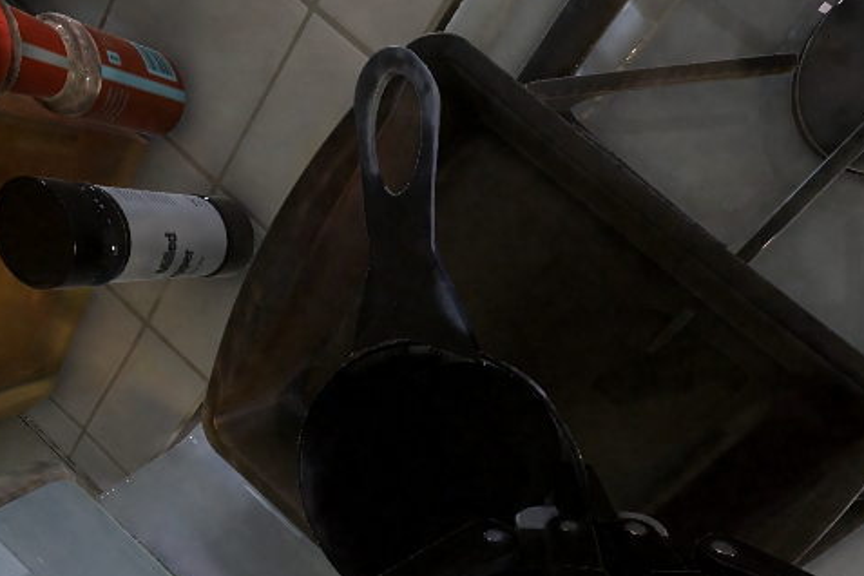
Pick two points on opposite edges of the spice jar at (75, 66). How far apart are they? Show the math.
True size: about 4.4 cm
Endpoints: (64, 115), (85, 23)
Size in pixels = sqrt((85 - 64)^2 + (115 - 23)^2) = 94 px
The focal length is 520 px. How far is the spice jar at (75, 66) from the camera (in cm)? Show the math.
Depth = focal length * true size / size in pixels = 520 * 4.4 / 94 = 24.3 cm
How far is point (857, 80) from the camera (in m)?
0.218
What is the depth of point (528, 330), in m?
0.245
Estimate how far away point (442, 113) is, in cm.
21.4
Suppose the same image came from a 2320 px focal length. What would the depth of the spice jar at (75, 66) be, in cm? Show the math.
Depth = focal length * true size / size in pixels = 2320 * 4.4 / 94 = 108.6 cm
